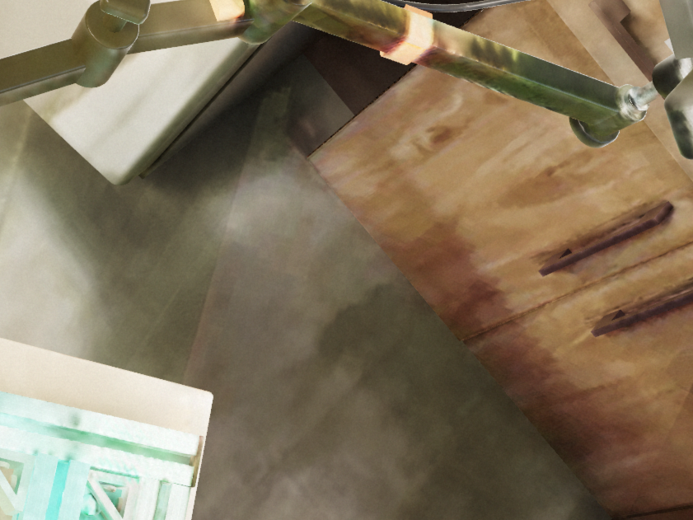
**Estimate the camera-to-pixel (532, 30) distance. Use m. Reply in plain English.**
I'd say 1.34 m.

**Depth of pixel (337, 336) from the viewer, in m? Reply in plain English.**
That's 1.84 m.

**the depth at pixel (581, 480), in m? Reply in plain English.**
I'd estimate 1.83 m.

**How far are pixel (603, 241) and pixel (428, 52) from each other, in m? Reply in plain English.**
I get 0.78 m.

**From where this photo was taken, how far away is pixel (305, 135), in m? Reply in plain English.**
About 1.91 m.

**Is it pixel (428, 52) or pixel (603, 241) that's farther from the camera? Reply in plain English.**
Pixel (603, 241) is deeper.

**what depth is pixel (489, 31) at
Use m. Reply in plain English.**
Somewhere near 1.38 m.

